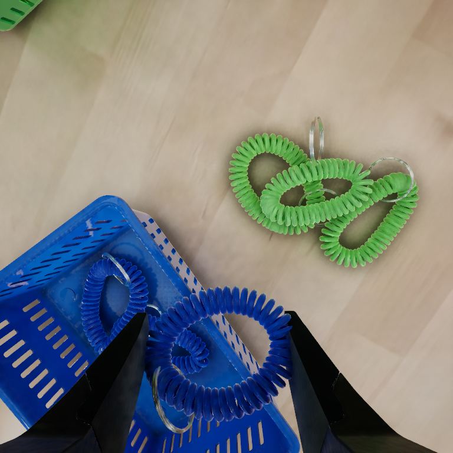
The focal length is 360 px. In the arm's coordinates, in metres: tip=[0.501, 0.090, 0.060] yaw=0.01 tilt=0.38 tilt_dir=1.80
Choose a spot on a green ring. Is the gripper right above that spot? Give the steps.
Green ring: pixel (271, 194)
Where the gripper would land: (230, 263)
Offset right in the picture ≈ 0.022 m
Offset up in the picture ≈ 0.044 m
Picture right, in the arm's axes = (cos(yaw), sin(yaw)) = (cos(0.01), sin(0.01)) = (1.000, 0.010)
Picture up, in the arm's axes = (-sin(yaw), cos(yaw)) = (-0.010, 1.000)
Move = offset right × picture right + offset up × picture up = 0.022 × (1.000, 0.010) + 0.044 × (-0.010, 1.000) = (0.022, 0.044) m
Goal = tip + move = (0.501, 0.090) + (0.022, 0.044) = (0.523, 0.134) m
Distance to move = √(0.022² + 0.044²) = 0.049 m
Lined up (within 0.02 m)? 0.049 ≥ 0.02, so no
